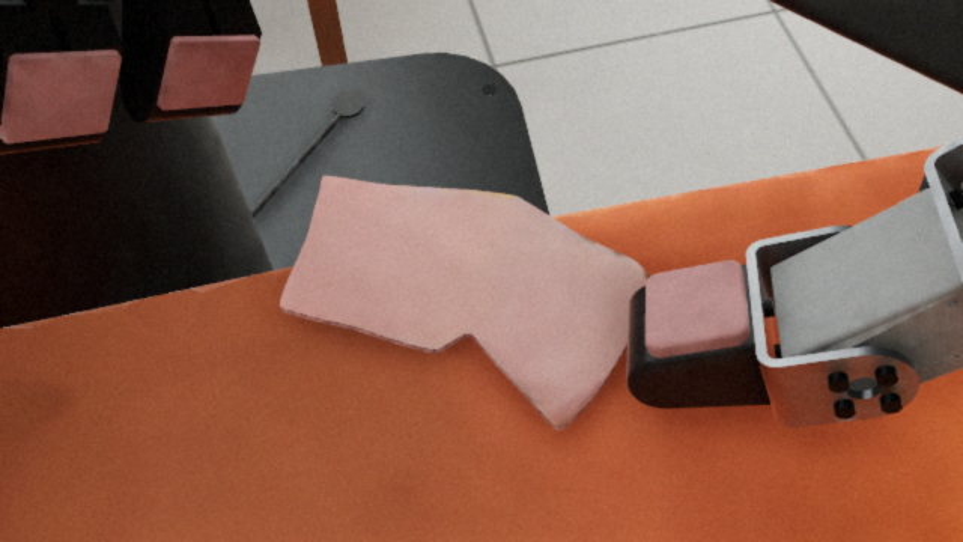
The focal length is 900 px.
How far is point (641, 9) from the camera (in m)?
1.391
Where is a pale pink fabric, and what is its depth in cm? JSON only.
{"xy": [534, 283], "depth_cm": 21.7}
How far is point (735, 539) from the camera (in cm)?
18.9
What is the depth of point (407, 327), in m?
0.211
